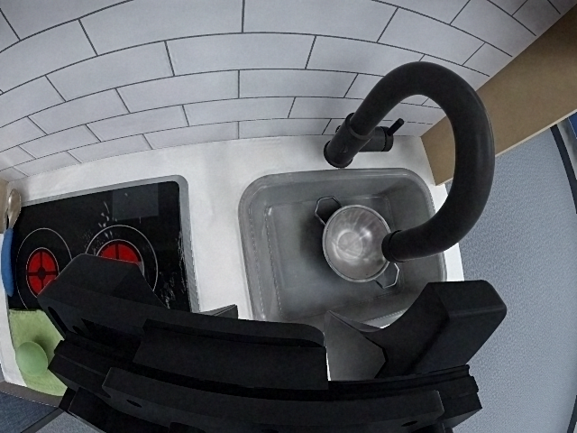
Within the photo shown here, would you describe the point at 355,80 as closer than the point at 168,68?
No

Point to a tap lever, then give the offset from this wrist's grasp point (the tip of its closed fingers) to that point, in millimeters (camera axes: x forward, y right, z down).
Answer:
[389,131], offset (96, 110, -149)

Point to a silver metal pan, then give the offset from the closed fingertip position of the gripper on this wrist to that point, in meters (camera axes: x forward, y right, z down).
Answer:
(351, 259), offset (0.183, 0.088, -0.003)

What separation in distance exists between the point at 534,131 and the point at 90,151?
0.454 meters

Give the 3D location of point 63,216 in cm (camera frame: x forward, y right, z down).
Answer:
(22.0, -25.6, -0.1)

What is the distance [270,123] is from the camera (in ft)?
0.851

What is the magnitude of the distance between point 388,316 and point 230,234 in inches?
7.56

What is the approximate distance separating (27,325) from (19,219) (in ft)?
0.429

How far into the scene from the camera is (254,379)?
31 millimetres

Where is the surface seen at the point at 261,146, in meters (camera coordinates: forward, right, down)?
(0.284, -0.030, -0.078)

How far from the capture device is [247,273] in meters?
0.247

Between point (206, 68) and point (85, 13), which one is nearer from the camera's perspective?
point (85, 13)

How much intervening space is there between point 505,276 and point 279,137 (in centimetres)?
151.8

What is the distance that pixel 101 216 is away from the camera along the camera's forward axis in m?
0.231

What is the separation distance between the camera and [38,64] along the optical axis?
3.85 inches

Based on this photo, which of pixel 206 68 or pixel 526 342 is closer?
pixel 206 68

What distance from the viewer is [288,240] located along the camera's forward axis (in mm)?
330

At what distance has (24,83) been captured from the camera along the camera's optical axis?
10.4cm

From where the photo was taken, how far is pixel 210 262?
24.7 cm
